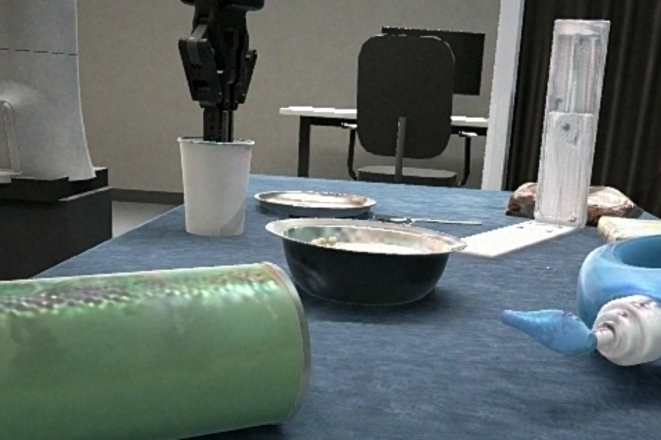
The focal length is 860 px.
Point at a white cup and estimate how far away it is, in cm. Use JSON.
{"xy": [226, 197], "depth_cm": 77.8}
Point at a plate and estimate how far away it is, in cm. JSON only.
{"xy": [332, 202], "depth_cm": 104.2}
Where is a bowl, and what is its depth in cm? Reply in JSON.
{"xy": [303, 256], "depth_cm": 55.4}
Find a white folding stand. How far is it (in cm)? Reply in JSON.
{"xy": [573, 101], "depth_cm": 93.9}
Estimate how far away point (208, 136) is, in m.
0.773
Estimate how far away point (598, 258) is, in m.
0.489
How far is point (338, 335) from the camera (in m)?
0.495
